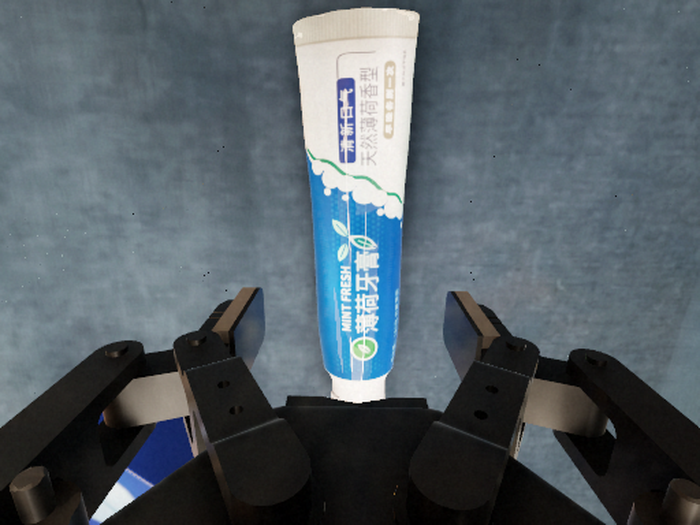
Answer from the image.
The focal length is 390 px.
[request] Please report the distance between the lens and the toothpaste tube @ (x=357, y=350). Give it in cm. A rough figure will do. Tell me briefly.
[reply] 18 cm, roughly.
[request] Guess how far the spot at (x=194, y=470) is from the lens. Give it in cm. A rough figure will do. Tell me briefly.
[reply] It's roughly 7 cm from the lens.
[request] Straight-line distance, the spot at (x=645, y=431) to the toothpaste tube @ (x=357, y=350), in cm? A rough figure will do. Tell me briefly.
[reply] Around 12 cm.
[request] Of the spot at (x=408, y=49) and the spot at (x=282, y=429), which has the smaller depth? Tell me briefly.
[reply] It looks like the spot at (x=282, y=429) is nearer.
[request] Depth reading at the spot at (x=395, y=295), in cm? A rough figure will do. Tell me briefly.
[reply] The camera is 19 cm from the spot at (x=395, y=295).
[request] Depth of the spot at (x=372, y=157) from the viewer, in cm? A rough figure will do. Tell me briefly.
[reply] 17 cm from the camera.
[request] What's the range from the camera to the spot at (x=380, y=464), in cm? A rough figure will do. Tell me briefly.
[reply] Roughly 7 cm from the viewpoint.
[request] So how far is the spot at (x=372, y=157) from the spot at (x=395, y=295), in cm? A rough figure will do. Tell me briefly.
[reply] My estimate is 7 cm.
